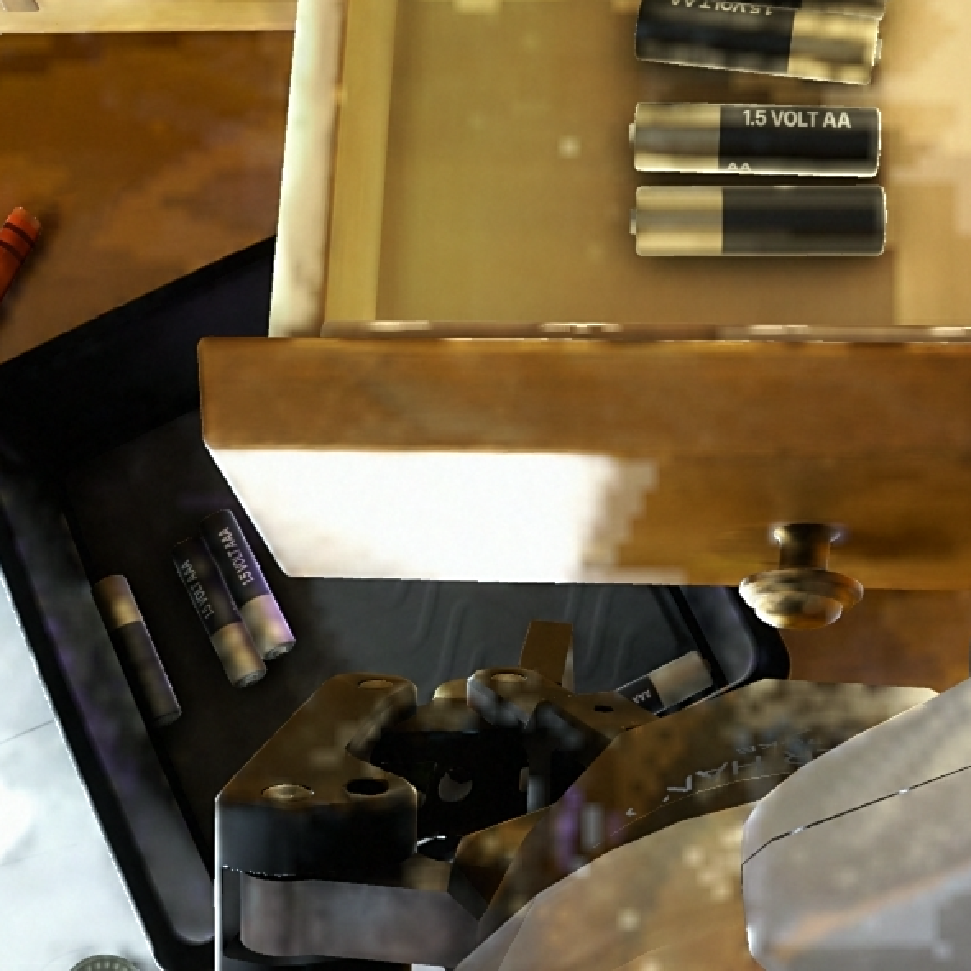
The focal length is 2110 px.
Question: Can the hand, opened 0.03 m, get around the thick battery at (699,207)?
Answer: Yes.

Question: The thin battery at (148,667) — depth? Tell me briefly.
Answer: Maybe 0.566 m.

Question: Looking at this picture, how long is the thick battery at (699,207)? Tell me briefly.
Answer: 0.050 m, roughly.

